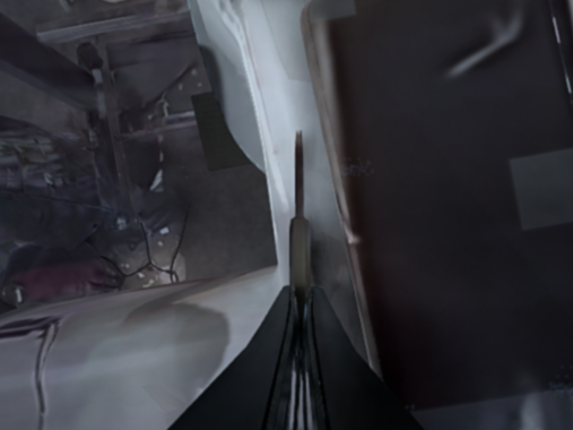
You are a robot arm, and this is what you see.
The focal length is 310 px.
What's the spatial distance between the surface at column 356, row 72 and the surface at column 331, row 418, in inches? Just the number. Answer: 3.5
Compared with the surface at column 331, row 418, is the surface at column 58, row 231 closer to the camera? True or false? Answer: false
Find the distance between the surface at column 241, row 164 and the camera. Measure in inches. Just the number. Answer: 34.9
What's the distance to the surface at column 356, row 72 from the camera position, in inches? Just the number. Answer: 3.7
What's the distance to the surface at column 157, row 366 from the camera position, in inches? Just the number. Answer: 4.8
Depth reading at the surface at column 205, row 128, in inches? Just the number. Answer: 34.0
Could you estimate how far the surface at column 402, row 362 is from the camera, in inches? Just the number. Answer: 3.7
